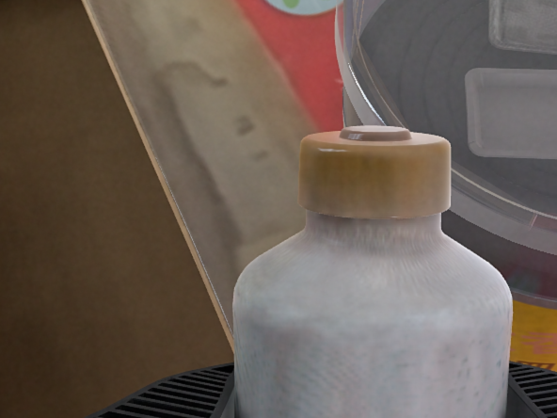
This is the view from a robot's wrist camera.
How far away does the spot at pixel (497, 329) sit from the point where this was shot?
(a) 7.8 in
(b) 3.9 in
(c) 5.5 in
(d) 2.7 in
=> c
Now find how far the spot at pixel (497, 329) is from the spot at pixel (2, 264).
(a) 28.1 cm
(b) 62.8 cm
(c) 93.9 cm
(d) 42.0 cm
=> d
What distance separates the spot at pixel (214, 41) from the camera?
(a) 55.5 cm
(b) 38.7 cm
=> b
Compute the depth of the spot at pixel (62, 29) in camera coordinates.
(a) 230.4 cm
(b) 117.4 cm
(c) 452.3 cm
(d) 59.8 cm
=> d
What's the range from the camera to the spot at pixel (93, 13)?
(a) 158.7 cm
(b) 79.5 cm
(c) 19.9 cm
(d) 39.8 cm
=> d
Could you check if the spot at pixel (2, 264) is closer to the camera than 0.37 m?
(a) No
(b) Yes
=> a
